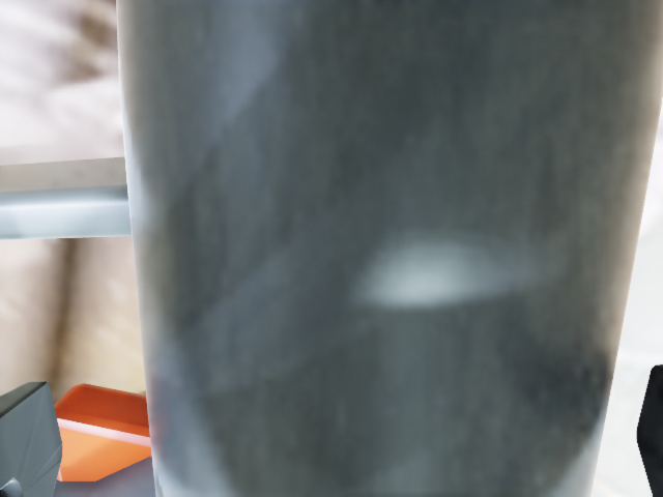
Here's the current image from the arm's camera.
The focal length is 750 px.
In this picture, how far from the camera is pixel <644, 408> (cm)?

11.2

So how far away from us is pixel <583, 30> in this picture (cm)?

6.8

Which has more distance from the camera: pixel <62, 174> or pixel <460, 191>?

pixel <62, 174>

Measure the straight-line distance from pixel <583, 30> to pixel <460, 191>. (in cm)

1.8

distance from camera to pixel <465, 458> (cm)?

8.3

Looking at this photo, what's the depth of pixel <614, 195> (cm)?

7.9

